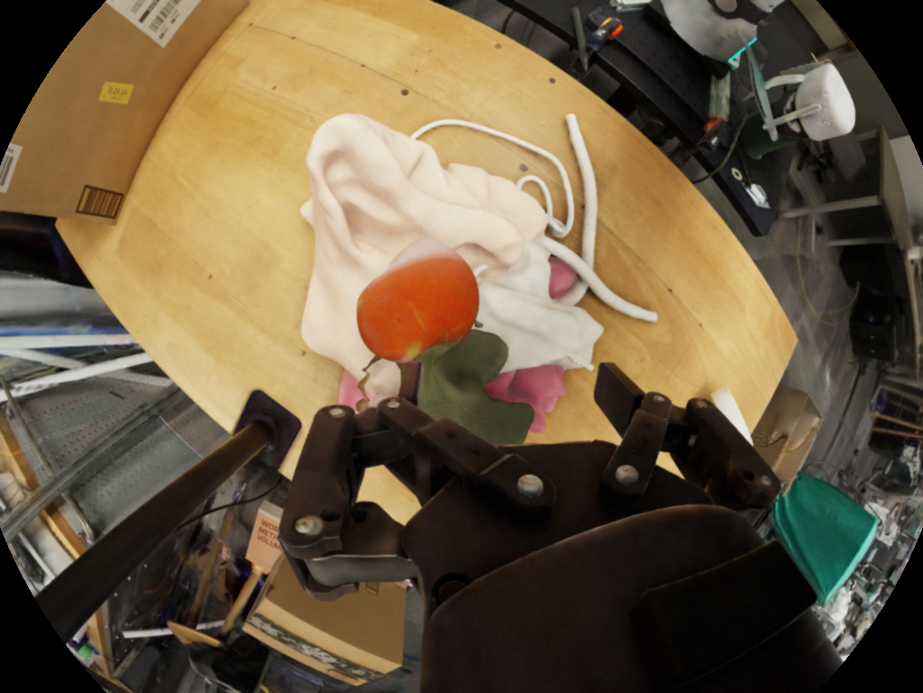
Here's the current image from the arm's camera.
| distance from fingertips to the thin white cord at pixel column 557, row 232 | 210 millimeters. |
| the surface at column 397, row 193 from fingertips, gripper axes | Left 62 millimeters, then up 90 millimeters, then forward 65 millimeters. |
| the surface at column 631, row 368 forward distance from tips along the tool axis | 161 millimeters. |
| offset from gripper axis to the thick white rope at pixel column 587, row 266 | Right 104 millimeters, then up 31 millimeters. |
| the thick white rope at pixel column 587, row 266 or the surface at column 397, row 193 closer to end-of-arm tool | The surface at column 397, row 193. |
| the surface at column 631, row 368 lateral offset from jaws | Right 178 millimeters. |
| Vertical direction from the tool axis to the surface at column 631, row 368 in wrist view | Down. |
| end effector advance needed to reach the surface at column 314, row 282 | 147 millimeters. |
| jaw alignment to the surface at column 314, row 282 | Left 157 millimeters, then up 20 millimeters. |
